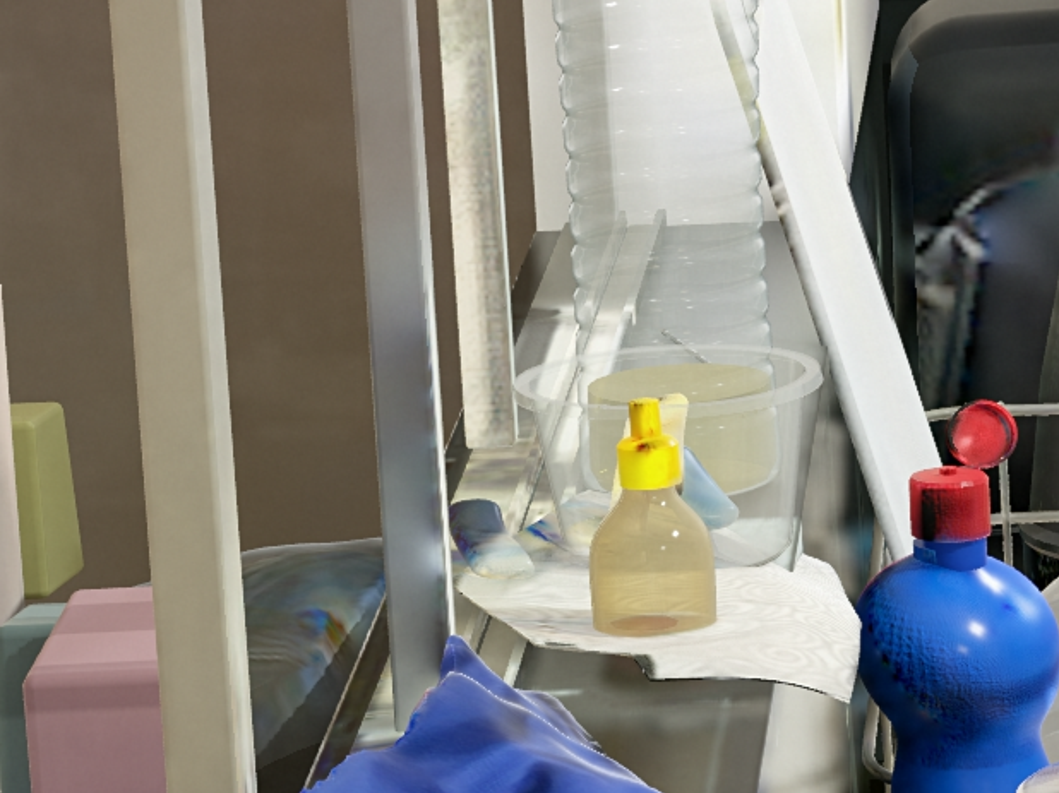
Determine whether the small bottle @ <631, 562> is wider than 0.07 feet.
Yes.
